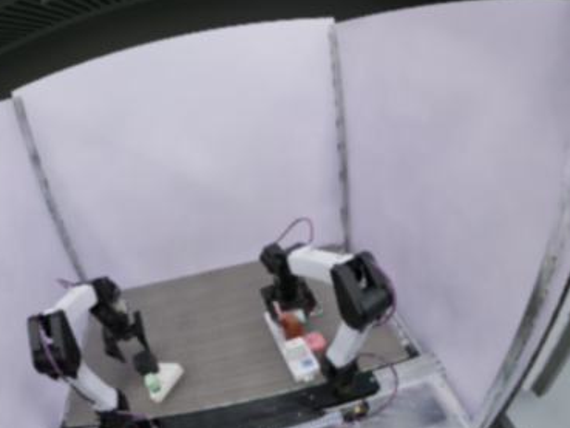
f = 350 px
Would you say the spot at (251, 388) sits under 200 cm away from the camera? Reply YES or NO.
YES
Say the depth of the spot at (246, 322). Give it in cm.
117.3 cm
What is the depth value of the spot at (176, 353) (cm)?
106.2 cm
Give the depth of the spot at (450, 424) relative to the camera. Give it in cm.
71.9 cm
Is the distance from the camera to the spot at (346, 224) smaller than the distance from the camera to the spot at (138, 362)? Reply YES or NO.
NO
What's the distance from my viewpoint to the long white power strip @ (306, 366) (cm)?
93.2 cm
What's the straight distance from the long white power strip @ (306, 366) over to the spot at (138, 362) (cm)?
50.7 cm
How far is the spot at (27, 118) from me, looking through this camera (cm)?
106.1 cm
